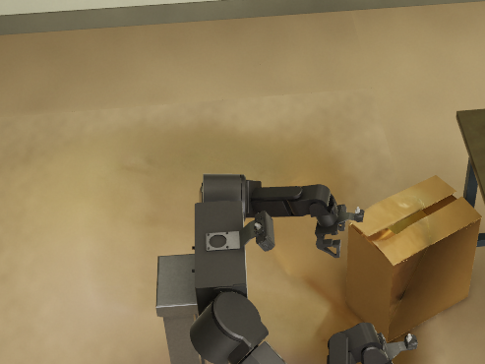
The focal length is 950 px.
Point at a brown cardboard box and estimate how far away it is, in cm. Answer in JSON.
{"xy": [437, 246], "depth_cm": 340.3}
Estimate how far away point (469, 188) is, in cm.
352.0
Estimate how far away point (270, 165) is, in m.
4.321
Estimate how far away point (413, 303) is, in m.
3.546
